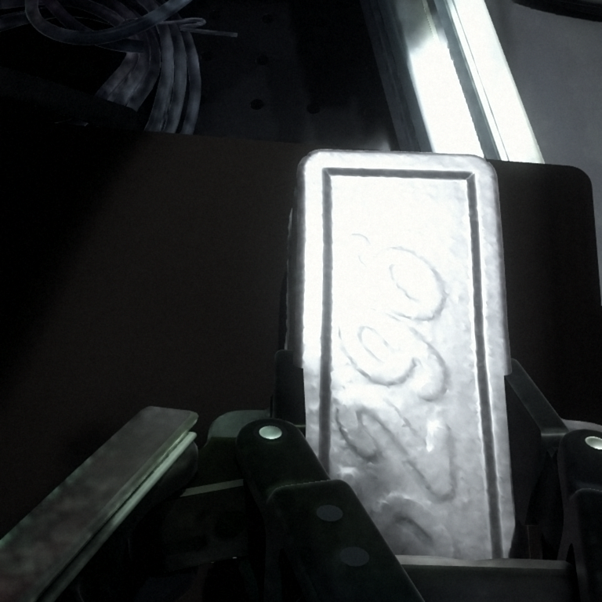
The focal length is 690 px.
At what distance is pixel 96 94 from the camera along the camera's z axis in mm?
284

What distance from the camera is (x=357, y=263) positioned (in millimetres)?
164

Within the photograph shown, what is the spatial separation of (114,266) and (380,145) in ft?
0.446

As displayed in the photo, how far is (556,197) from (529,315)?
0.145ft

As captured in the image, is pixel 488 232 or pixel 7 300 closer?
pixel 488 232

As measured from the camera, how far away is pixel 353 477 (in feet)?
0.480

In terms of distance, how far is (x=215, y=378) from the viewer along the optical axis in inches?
8.17

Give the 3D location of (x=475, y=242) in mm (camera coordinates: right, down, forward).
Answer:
(42, -14, 167)

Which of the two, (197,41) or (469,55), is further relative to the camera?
(197,41)

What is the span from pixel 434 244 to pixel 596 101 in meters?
0.207

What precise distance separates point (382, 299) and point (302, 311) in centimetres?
1.9

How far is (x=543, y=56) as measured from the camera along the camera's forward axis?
0.336 metres

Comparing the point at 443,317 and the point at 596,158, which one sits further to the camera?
the point at 596,158

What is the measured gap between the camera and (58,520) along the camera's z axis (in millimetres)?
91

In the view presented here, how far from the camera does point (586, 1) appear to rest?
339mm

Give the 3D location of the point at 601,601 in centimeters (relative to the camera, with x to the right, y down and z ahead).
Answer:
(3.5, 3.5, 8.1)

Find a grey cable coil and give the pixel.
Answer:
(135,79)

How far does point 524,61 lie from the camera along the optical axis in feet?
1.099
